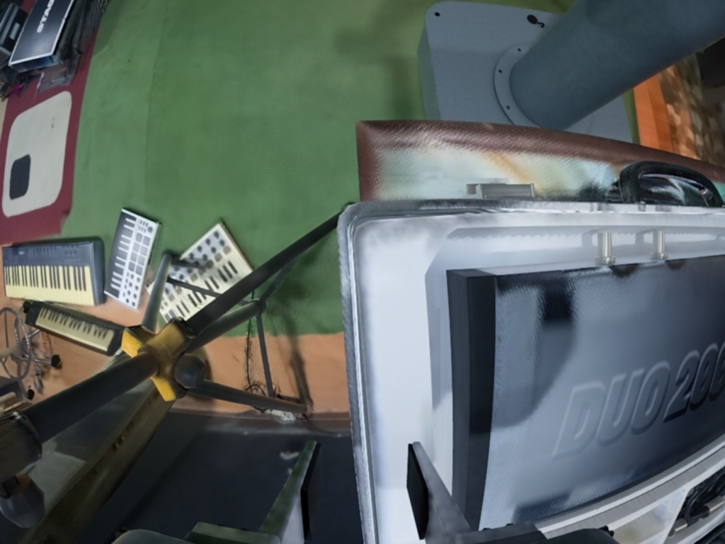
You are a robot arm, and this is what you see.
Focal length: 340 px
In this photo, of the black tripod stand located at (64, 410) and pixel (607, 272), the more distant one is the black tripod stand located at (64, 410).
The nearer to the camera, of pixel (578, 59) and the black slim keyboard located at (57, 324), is pixel (578, 59).
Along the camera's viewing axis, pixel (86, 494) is 38.8 cm out.
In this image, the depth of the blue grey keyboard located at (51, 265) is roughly 95.5 cm.
